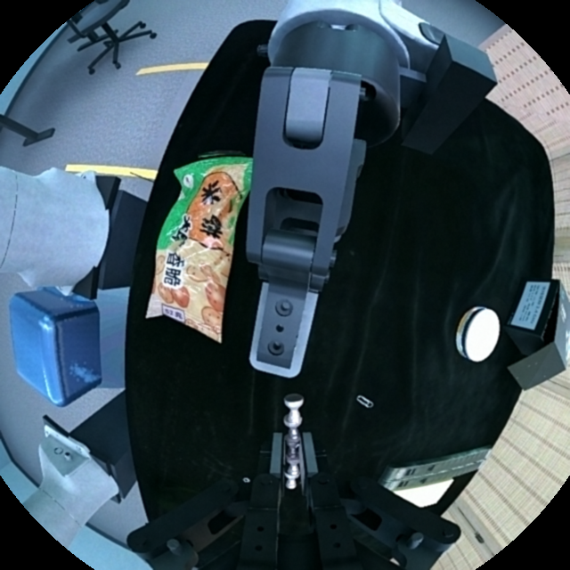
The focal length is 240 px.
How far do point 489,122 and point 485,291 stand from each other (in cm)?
31.5

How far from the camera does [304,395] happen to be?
0.263m

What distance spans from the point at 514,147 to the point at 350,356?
1.647 feet

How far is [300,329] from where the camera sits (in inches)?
3.62

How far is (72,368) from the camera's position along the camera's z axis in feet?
1.020

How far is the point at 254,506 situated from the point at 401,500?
0.063m

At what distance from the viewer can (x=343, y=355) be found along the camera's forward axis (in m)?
0.260

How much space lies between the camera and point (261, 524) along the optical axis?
0.054 m

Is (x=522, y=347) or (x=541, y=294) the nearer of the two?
(x=541, y=294)

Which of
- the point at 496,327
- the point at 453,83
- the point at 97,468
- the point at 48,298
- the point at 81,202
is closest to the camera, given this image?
the point at 453,83

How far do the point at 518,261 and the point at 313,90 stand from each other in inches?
17.16

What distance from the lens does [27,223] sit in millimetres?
123

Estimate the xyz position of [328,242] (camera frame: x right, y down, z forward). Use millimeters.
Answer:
(11, -11, 61)

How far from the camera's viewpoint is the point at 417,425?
26.8cm

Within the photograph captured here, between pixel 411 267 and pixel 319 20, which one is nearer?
pixel 319 20

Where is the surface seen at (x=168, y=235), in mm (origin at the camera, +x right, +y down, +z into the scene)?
(-118, -50, 217)

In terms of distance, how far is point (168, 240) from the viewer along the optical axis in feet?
0.678
